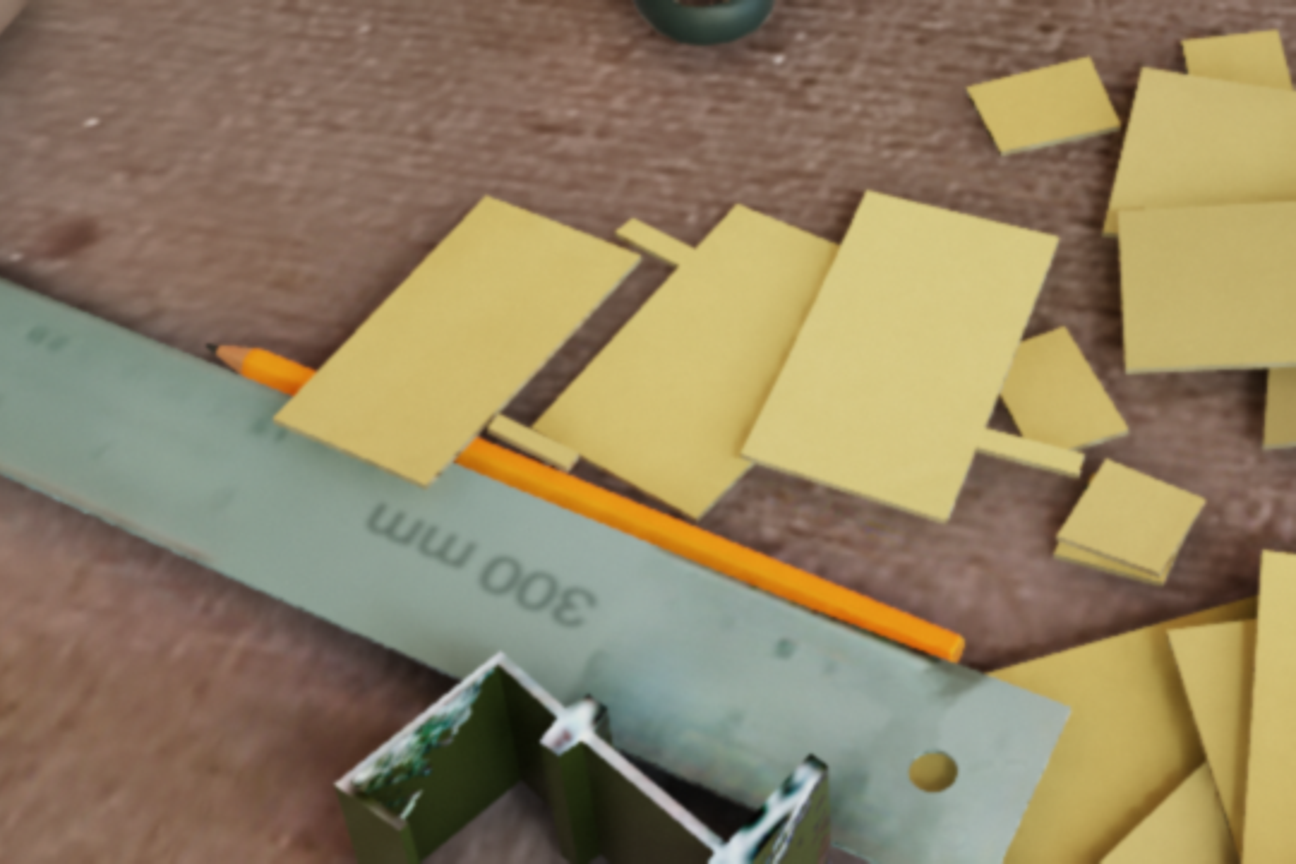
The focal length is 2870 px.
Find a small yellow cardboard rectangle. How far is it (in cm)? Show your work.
Position in the image: (1105, 524)
Edge pixels: (1080, 498), (1183, 540)
Size in the image = √((1183 − 1080)² + (540 − 498)²) = 111 px
True size ≈ 1.8 cm
Distance from the camera = focal length × true size / size in the image = 2870 × 1.8 / 111 = 46.5 cm
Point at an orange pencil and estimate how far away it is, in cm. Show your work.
Position in the image: (718, 553)
Edge pixels: (463, 449), (962, 653)
Size in the image = √((962 − 463)² + (653 − 449)²) = 539 px
True size ≈ 9.5 cm
Distance from the camera = focal length × true size / size in the image = 2870 × 9.5 / 539 = 50.6 cm
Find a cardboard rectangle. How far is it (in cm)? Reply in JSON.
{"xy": [478, 301], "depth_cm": 52.4}
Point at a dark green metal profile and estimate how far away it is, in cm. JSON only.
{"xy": [380, 800], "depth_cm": 43.8}
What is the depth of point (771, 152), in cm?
54.7
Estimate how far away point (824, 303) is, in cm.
51.6
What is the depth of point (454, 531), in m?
0.491
